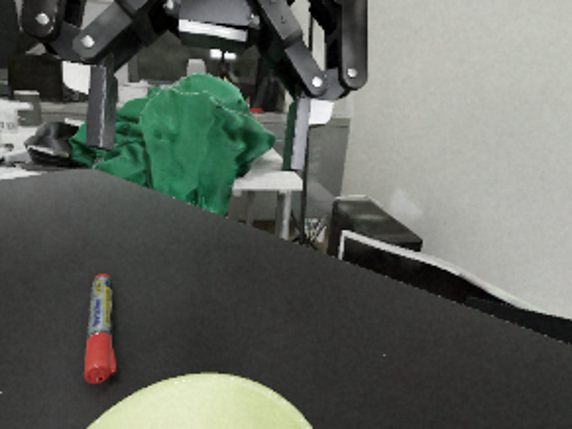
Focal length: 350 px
Find the real distance, not the image one, between pixel (502, 229) and pixel (331, 410). Give it in mm.
1011 mm
Compared with pixel (105, 229), is the marker seen at (103, 286) farther from the camera? Reply YES or NO.
NO
Which sits closer to the camera, pixel (331, 410) or pixel (502, 229), in this frame?
pixel (331, 410)
